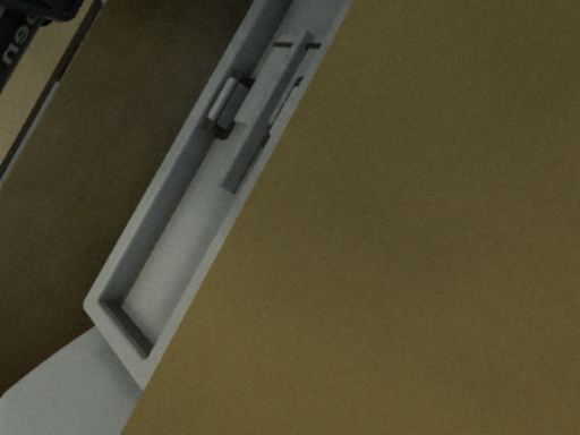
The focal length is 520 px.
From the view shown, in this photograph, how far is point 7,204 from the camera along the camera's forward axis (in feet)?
0.610

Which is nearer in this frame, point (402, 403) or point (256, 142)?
point (402, 403)

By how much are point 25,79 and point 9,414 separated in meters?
0.116

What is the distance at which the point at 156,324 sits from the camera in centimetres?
16.0

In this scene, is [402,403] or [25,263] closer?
[402,403]

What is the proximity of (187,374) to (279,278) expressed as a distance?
0.021 meters

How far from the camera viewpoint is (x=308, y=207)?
8.2cm

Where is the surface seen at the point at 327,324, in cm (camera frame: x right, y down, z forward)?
(0.6, 1.6, 7.9)

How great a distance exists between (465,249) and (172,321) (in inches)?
3.46

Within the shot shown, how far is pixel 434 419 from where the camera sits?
0.244ft

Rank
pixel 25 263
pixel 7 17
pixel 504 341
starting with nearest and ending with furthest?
pixel 504 341 → pixel 7 17 → pixel 25 263

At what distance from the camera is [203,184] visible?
0.575 feet

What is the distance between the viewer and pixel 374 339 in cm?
7.7

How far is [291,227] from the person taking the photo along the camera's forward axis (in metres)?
0.082

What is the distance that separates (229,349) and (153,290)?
9.4 centimetres

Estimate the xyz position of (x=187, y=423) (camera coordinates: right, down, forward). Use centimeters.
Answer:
(-1.6, 3.2, 8.1)

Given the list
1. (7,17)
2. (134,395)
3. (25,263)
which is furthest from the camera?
(25,263)

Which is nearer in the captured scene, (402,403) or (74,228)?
(402,403)

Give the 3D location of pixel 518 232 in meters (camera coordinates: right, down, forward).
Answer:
(0.033, 0.002, 0.076)

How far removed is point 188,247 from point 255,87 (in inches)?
2.25

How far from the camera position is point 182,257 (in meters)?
0.165

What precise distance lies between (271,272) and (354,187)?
0.061 feet

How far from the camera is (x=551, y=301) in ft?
0.243
